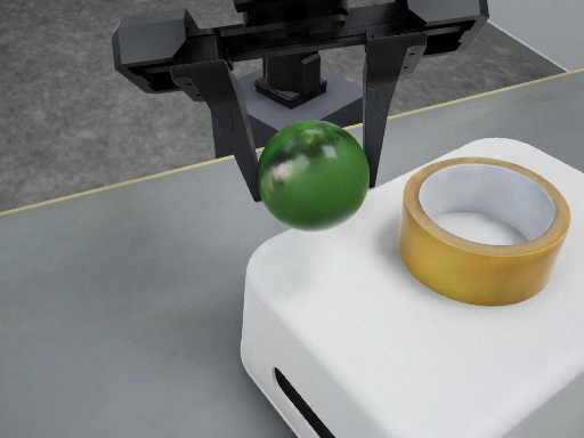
Operator: what is distance of the green avocado at x=317, y=169 to the camera
Report lengths in inches.
Robot: 11.4 inches
Operator: what is distance of the point at x=405, y=366 to the camera
Report lengths in inches.
Robot: 12.4 inches
Operator: what is distance of the point at x=222, y=201 to the camera
Report lengths in inches.
Robot: 22.4 inches
Operator: what is distance of the point at x=494, y=108 to the camera
Report lengths in inches.
Robot: 27.2 inches
Operator: what is distance of the point at x=213, y=40 to the camera
Report lengths in inches.
Robot: 12.1 inches
Operator: what is distance of the point at x=207, y=202 to the camera
Report lengths in inches.
Robot: 22.4 inches
